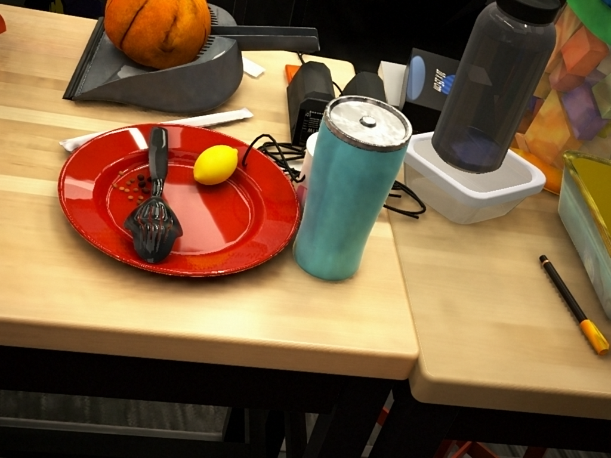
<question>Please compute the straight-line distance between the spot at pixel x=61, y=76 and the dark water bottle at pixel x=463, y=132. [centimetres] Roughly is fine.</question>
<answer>52 centimeters</answer>
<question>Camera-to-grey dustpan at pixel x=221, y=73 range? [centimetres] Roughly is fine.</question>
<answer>101 centimeters</answer>
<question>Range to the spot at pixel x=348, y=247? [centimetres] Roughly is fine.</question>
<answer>81 centimeters</answer>
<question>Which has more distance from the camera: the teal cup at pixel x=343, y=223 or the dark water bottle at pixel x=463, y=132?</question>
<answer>the dark water bottle</answer>
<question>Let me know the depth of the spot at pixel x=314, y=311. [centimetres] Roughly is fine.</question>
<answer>80 centimeters</answer>
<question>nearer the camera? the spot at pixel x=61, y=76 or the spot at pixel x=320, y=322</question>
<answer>the spot at pixel x=320, y=322</answer>
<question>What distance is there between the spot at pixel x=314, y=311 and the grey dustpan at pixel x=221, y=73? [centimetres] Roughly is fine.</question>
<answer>37 centimeters</answer>
